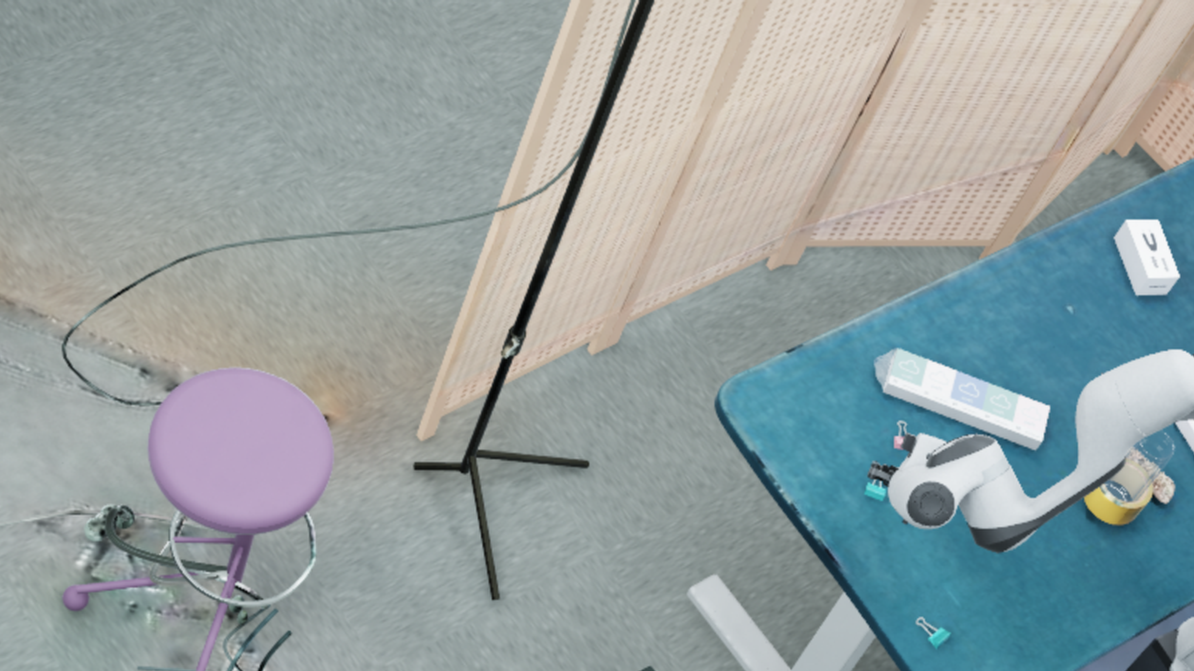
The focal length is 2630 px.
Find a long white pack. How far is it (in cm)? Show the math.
Location: (987, 413)
Edges: (873, 363), (1045, 429)
Size in pixels = sqrt((1045 - 873)**2 + (429 - 363)**2) = 184 px
Physical size ~ 31.0 cm
Depth = focal length * physical size / size in pixels = 2630 * 31.0 / 184 = 443.1 cm
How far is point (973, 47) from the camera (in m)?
4.958
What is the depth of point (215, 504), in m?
4.153
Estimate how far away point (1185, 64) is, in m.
5.616
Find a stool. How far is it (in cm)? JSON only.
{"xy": [249, 421], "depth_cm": 424.9}
